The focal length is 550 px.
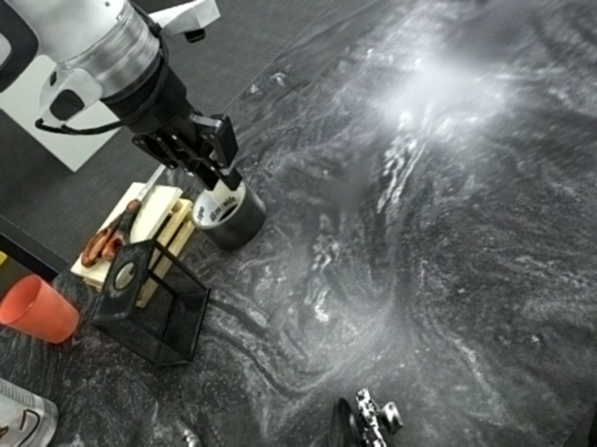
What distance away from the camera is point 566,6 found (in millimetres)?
692

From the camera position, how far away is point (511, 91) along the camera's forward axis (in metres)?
0.650

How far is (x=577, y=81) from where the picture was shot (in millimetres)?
611

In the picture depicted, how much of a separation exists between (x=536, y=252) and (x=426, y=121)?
0.242 metres

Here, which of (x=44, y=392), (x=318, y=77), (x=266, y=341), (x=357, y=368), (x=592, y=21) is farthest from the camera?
(x=318, y=77)

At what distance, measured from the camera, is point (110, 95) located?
51.5 cm

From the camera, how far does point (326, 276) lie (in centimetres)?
61.6

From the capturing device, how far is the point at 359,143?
724 mm

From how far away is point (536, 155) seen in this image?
1.896ft

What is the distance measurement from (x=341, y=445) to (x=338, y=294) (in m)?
0.176

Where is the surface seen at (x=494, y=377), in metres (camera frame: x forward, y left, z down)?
(0.464, -0.164, 0.129)

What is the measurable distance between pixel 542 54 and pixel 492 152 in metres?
0.156

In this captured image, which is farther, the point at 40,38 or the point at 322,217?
the point at 322,217

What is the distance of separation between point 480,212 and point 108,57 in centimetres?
38.9

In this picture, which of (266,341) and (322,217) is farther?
(322,217)

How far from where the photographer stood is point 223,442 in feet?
1.810

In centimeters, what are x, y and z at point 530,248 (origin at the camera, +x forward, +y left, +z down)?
(51.9, -21.7, 2.3)
